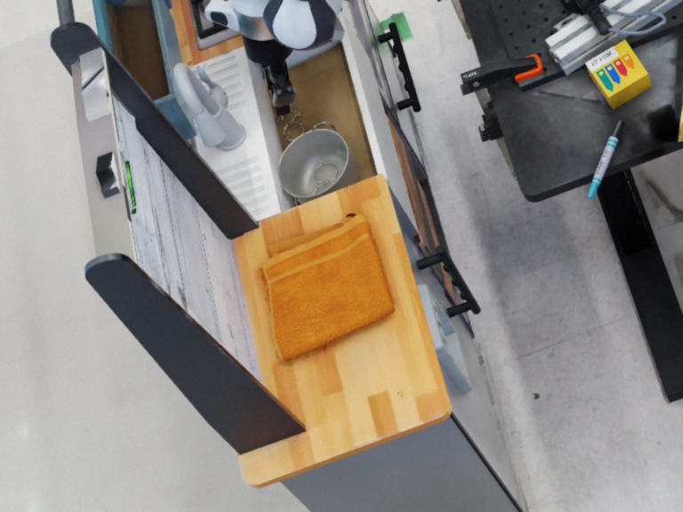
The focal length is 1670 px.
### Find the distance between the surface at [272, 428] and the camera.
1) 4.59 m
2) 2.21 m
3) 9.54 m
2

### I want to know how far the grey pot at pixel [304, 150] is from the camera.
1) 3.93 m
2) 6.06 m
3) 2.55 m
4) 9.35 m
3

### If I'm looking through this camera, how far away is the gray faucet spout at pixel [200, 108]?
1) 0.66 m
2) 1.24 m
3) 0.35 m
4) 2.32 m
4

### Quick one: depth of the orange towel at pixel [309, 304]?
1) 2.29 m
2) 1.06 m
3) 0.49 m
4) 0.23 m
1

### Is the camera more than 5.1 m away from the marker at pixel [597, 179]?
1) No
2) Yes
1

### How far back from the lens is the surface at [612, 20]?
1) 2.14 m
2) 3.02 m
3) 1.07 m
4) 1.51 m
1

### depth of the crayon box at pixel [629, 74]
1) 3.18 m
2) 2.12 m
2

